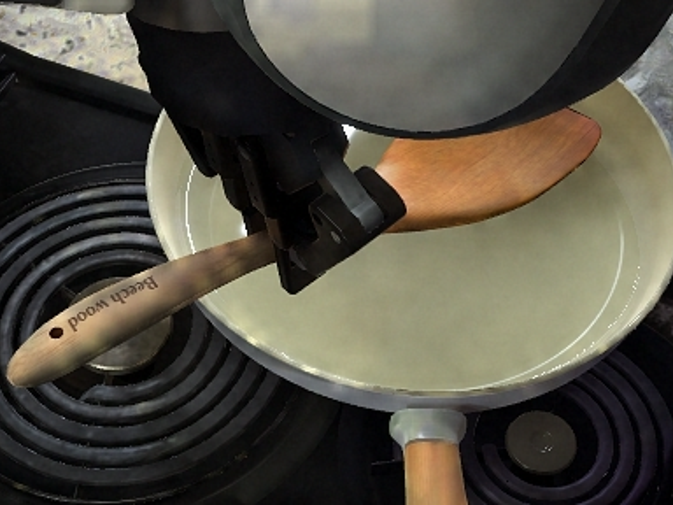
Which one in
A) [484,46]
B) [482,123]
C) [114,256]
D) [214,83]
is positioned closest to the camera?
[484,46]

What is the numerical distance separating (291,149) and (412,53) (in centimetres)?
20.5

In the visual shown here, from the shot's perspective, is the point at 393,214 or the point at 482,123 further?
the point at 393,214

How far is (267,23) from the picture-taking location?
0.792ft

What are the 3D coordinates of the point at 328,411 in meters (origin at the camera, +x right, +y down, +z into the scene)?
(-0.004, 0.082, 0.653)

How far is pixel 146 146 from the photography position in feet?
2.502

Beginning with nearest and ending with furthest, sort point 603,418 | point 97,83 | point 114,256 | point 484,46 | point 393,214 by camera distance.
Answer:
point 484,46 < point 393,214 < point 603,418 < point 114,256 < point 97,83

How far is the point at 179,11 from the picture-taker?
37.1 cm

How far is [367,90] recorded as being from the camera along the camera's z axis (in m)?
0.246

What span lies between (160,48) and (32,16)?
537 mm

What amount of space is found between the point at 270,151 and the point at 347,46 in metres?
0.218

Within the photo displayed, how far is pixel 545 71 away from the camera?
0.789 feet

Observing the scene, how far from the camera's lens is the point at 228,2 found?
244 millimetres

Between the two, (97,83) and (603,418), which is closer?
(603,418)

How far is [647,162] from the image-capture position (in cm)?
71.6

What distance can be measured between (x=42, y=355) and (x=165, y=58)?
0.128m

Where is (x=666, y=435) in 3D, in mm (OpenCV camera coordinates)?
(165, 91, 635)

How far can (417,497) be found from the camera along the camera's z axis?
21.96 inches

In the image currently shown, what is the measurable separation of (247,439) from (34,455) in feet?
0.365

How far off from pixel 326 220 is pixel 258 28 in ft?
0.661

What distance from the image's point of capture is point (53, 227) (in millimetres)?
712

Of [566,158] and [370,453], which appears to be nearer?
[566,158]

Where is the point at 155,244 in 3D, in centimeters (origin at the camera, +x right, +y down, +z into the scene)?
(-10.1, -0.4, 70.6)
